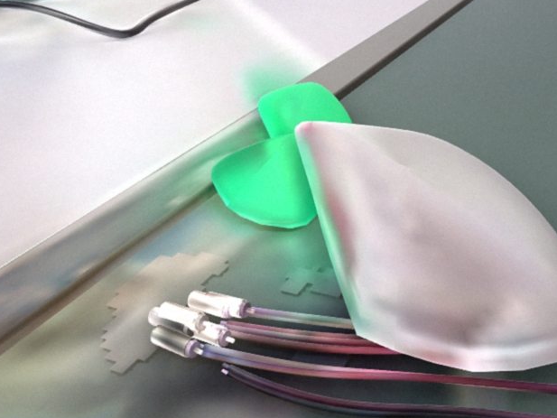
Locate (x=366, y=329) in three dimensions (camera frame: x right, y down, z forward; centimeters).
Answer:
(2.0, 2.8, 16.0)

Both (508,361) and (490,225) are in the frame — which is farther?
(490,225)

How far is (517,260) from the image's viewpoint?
16.8cm

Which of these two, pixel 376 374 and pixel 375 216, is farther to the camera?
pixel 375 216

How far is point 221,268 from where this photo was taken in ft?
0.71

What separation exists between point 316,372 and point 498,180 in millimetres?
89

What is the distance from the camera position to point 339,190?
0.21 m

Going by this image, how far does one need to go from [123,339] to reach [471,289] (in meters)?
0.09

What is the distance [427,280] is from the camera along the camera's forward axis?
164mm

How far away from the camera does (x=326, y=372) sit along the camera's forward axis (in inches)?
6.44

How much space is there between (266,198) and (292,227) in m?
0.02

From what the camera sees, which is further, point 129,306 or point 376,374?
point 129,306

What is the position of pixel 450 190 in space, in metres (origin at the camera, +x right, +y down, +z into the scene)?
(0.049, -0.005, 0.195)

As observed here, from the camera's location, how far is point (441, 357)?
0.493 feet

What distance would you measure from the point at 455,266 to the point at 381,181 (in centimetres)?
4.6

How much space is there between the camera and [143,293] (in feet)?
0.68

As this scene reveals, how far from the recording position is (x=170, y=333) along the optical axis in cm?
18.0
